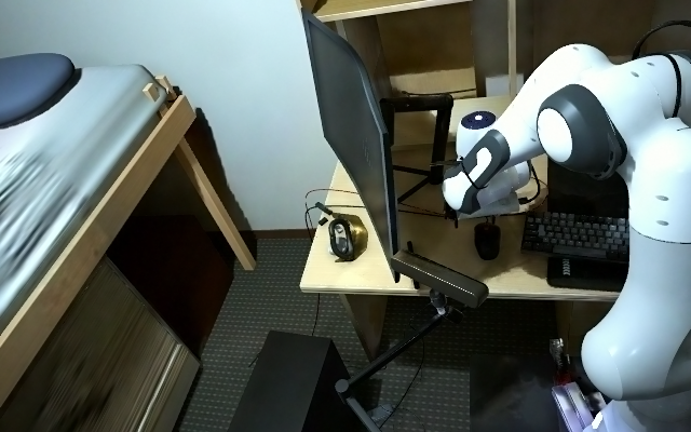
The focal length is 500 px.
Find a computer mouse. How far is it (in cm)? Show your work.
Location: (488, 251)
Endpoints: (474, 240), (500, 240)
Span in pixels = 500 - 474 = 26 px
Real span ~ 6.6 cm
Depth = focal length * real span / span in pixels = 500 * 6.6 / 26 = 126.9 cm
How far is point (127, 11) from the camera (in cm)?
182.0
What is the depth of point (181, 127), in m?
1.928
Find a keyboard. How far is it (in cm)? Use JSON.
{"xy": [584, 243], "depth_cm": 121.5}
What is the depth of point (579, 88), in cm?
57.7
